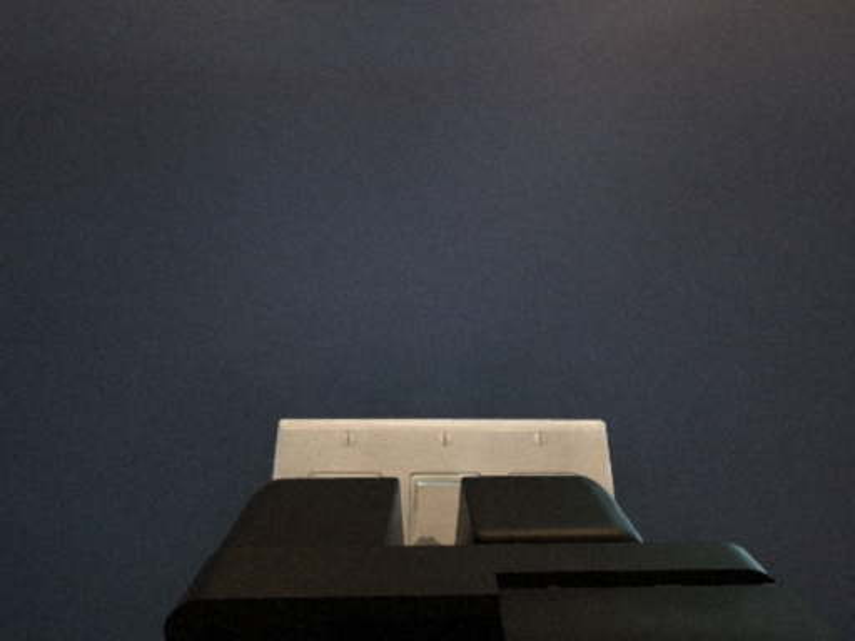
> If I wanted my jaws lined up with point [445, 444], how far would I slide sideways?
right 0.9 cm
> If I wanted my jaws lined up with point [465, 454], how far would I slide sideways?
right 1.9 cm
> If I wanted my jaws lined up with point [321, 436], how far would I slide sideways?
left 4.9 cm
> How far forward of the tool tip is point [445, 444], along the tool axis?
2.9 cm
